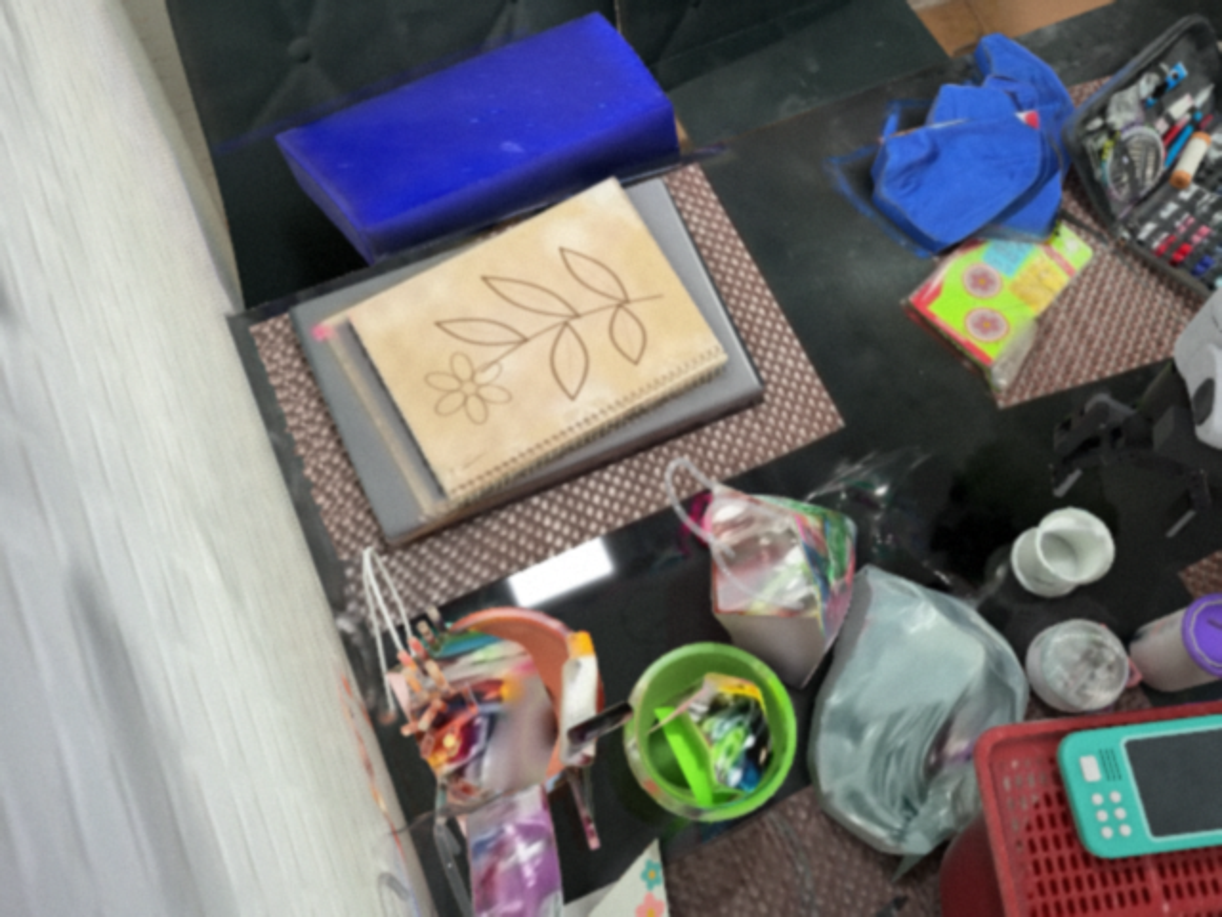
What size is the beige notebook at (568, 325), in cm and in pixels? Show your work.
Real size ≈ 27.6 cm
Opposite edges: (399, 411), (673, 272)
Size in the image = sqrt((673 - 399)^2 + (411 - 272)^2) = 307 px
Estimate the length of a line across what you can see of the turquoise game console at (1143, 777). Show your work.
Real size ≈ 8.8 cm
Opposite edges: (1137, 724), (1153, 851)
Size in the image = sqrt((1153 - 1137)^2 + (851 - 724)^2) = 128 px
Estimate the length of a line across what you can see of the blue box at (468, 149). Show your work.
Real size ≈ 34.3 cm
Opposite edges: (317, 204), (654, 82)
Size in the image = sqrt((654 - 317)^2 + (204 - 82)^2) = 358 px
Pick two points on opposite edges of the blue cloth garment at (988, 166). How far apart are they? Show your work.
Real size ≈ 21.4 cm
Opposite edges: (917, 242), (1063, 88)
Size in the image = sqrt((1063 - 917)^2 + (242 - 88)^2) = 212 px
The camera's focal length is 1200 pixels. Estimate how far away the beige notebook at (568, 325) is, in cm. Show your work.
Depth = focal length * real size / size in the image = 1200 * 27.6 / 307 = 107.9 cm
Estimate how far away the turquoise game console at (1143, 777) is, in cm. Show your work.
Depth = focal length * real size / size in the image = 1200 * 8.8 / 128 = 82.5 cm
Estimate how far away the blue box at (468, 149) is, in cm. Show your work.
Depth = focal length * real size / size in the image = 1200 * 34.3 / 358 = 115.0 cm
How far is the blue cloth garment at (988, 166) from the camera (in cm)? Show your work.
Depth = focal length * real size / size in the image = 1200 * 21.4 / 212 = 121.1 cm
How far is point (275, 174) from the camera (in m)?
1.290
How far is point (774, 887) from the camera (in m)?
0.964
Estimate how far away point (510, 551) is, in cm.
104.0
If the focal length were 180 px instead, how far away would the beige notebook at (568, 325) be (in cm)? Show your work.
Depth = focal length * real size / size in the image = 180 * 27.6 / 307 = 16.2 cm
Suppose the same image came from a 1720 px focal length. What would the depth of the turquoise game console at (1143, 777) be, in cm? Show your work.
Depth = focal length * real size / size in the image = 1720 * 8.8 / 128 = 118.3 cm
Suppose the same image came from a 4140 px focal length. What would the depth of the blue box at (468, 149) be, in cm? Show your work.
Depth = focal length * real size / size in the image = 4140 * 34.3 / 358 = 396.7 cm
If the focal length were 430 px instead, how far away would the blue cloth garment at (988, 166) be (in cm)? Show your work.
Depth = focal length * real size / size in the image = 430 * 21.4 / 212 = 43.4 cm
